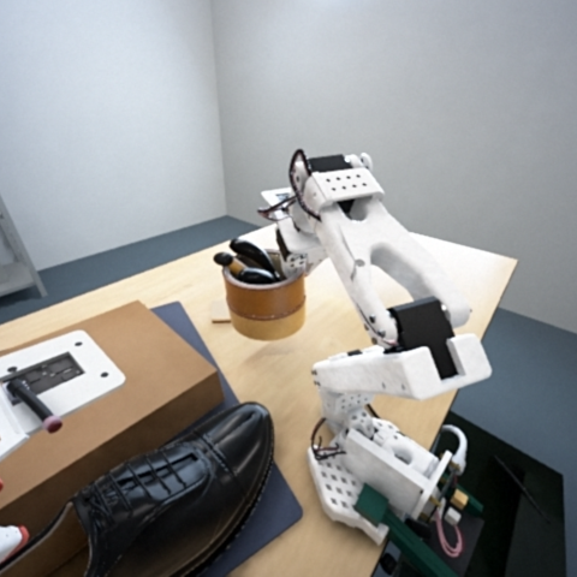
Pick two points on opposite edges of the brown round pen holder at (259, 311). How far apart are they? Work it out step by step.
True span ~ 9.9 cm
Edge pixels: (226, 301), (305, 288)
Span in the image = sqrt((305 - 226)**2 + (301 - 288)**2) = 80 px
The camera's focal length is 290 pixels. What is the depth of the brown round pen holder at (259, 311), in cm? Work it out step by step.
Distance from the camera = focal length * true span / span in the image = 290 * 9.9 / 80 = 35.9 cm
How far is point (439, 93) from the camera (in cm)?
161.8
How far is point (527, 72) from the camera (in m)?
1.37
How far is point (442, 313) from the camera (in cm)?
16.9
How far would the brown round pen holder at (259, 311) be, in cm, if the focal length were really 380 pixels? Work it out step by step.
Distance from the camera = focal length * true span / span in the image = 380 * 9.9 / 80 = 47.0 cm
